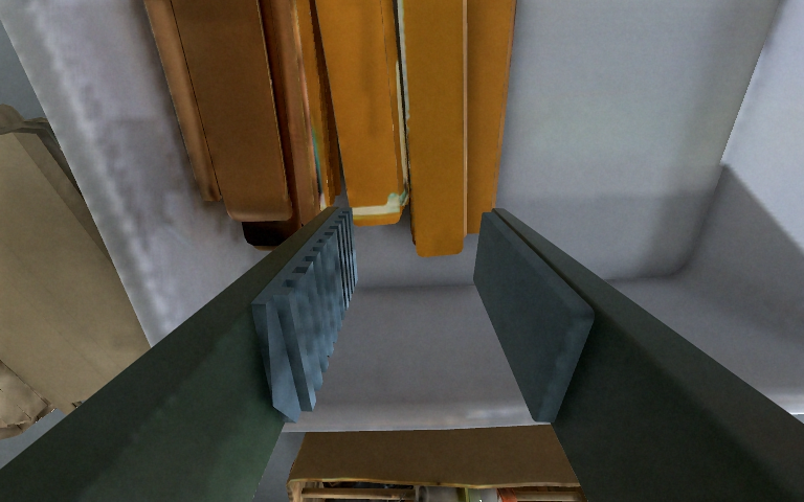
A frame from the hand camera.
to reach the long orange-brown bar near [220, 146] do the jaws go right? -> Nope.
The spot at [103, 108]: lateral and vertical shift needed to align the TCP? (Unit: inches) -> Left 4 inches and up 1 inch.
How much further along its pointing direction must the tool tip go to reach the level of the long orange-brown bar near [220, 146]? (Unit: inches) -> 1 inch.
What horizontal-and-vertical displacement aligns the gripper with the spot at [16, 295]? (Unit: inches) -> Left 6 inches and down 1 inch.
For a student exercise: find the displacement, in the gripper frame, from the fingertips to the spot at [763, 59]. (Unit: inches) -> Right 7 inches, up 3 inches and forward 4 inches.
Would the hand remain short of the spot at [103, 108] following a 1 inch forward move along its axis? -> Nope.
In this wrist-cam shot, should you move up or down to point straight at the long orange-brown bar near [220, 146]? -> Up.
